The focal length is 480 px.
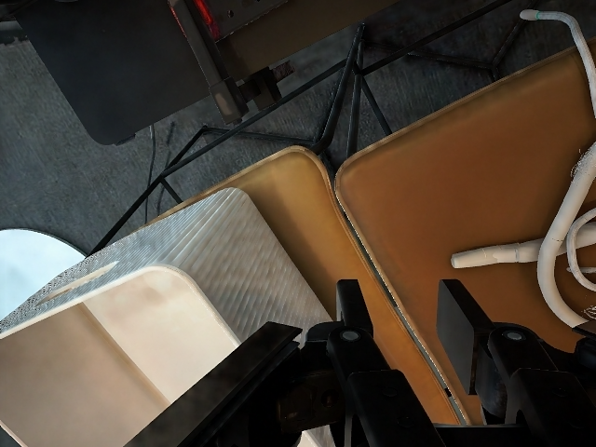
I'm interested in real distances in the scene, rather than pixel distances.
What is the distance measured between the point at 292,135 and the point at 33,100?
0.718 metres

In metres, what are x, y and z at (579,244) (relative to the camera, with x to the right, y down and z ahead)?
(0.254, 0.019, 0.431)

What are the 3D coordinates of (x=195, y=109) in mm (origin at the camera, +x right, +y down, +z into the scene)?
(-261, -290, 1212)

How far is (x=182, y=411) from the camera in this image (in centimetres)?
8.9

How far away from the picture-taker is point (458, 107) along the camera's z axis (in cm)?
41.5

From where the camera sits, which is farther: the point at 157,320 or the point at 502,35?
the point at 502,35

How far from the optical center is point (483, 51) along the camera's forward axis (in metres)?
1.029

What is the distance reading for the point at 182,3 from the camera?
0.361m

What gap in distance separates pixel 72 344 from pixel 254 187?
289 mm

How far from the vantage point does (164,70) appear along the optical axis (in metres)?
0.418

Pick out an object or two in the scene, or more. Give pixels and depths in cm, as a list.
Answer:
- brown leather chair (293, 170): 43.2 cm
- white rope (575, 190): 39.3 cm
- long white cord (566, 17): 41.1 cm

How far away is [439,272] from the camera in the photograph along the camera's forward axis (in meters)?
0.458

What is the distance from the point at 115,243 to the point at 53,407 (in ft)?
0.607

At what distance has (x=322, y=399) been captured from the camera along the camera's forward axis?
0.119m

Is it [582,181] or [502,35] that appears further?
[502,35]

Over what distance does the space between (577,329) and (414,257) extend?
33.3 cm

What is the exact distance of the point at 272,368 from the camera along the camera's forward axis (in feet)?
0.346

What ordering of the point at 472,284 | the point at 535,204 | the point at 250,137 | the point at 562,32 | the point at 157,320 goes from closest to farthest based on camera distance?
the point at 535,204, the point at 472,284, the point at 157,320, the point at 562,32, the point at 250,137
